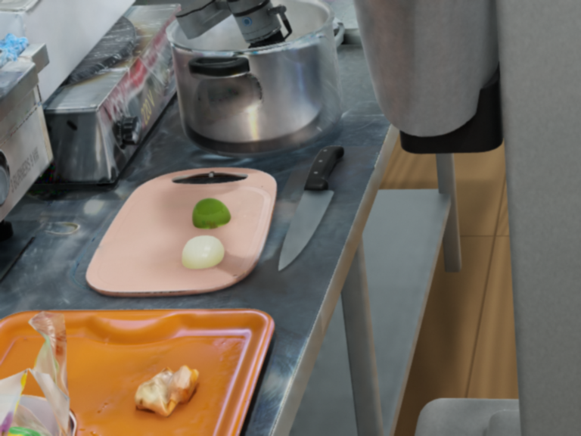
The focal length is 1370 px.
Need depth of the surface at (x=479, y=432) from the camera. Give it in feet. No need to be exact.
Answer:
roughly 7 ft
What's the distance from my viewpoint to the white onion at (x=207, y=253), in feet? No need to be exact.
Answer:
roughly 6 ft
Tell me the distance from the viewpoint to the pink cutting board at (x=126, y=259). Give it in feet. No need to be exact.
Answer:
roughly 6 ft
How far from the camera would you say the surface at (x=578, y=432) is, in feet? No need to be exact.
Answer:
roughly 6 ft
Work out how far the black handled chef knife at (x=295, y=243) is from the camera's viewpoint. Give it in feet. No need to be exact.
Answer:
roughly 6 ft
